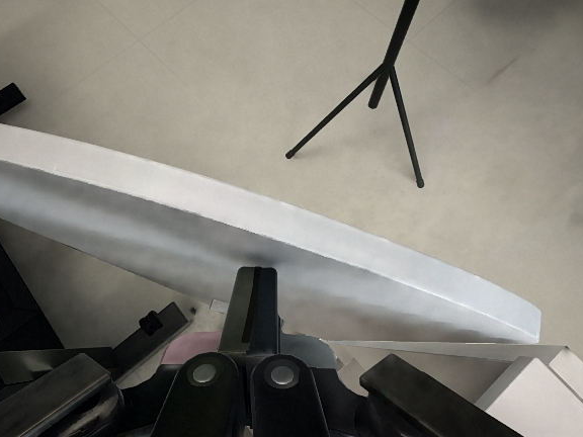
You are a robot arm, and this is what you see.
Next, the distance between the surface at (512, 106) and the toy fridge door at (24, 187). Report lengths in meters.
1.297 m
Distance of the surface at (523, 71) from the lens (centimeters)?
116.7 cm
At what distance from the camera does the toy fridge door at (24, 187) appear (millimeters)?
102 mm
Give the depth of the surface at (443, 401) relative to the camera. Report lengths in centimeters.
5.8 cm
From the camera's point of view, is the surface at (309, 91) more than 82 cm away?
yes
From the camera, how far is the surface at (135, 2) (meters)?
1.244 m
